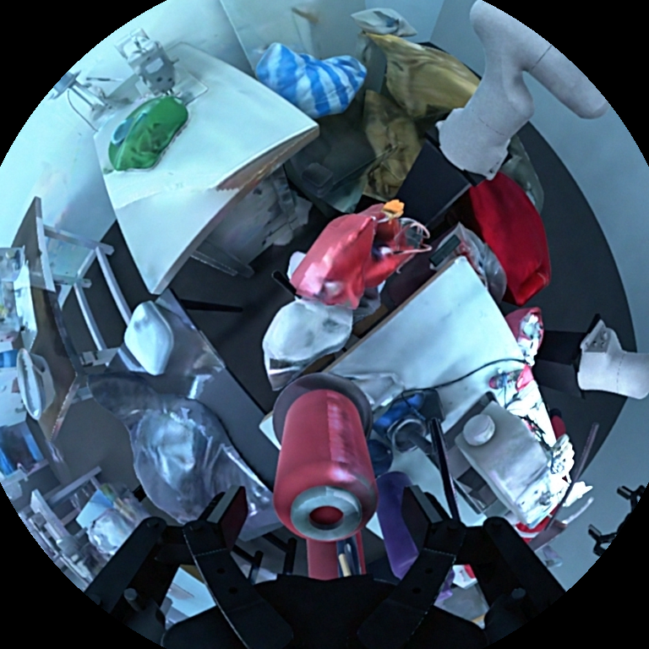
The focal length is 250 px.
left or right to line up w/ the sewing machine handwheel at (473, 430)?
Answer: Right for the sewing machine handwheel at (473, 430).
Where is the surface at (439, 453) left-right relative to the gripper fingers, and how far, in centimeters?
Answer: 14.1 centimeters right or so.
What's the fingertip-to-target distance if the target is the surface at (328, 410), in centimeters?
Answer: The surface at (328, 410) is 8.1 centimeters away.
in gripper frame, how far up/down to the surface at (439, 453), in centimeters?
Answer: In the gripper's frame, the vertical correction needed to align with the surface at (439, 453) is 5.0 centimeters down.
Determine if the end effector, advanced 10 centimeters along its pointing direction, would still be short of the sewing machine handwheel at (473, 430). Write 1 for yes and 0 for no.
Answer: 1
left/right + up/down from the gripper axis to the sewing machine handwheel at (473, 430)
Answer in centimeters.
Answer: Move the gripper 27.0 centimeters right and 7.3 centimeters down.
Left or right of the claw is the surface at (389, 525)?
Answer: Should be right.
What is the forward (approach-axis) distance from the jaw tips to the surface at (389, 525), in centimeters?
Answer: About 21.1 centimeters along the axis.
